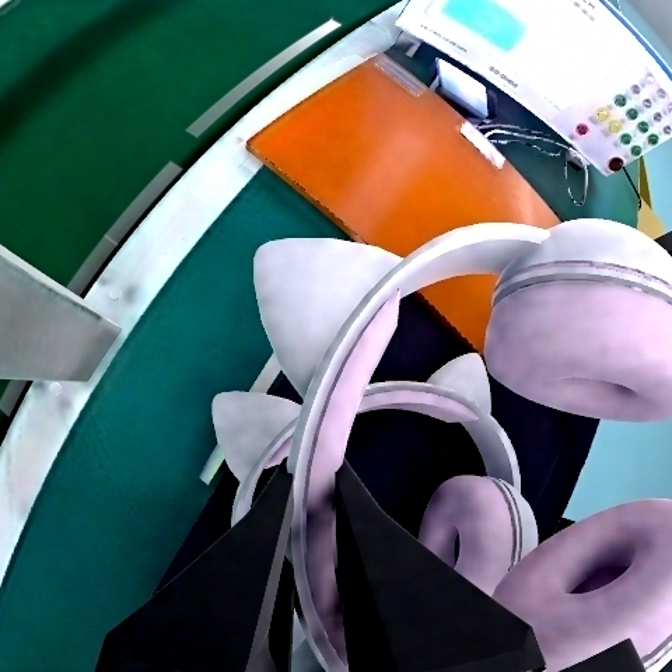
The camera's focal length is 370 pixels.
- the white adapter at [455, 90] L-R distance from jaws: right 5.4 inches
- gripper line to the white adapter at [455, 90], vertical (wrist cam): up 6.9 inches
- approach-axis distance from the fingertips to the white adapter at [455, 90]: 10.7 inches
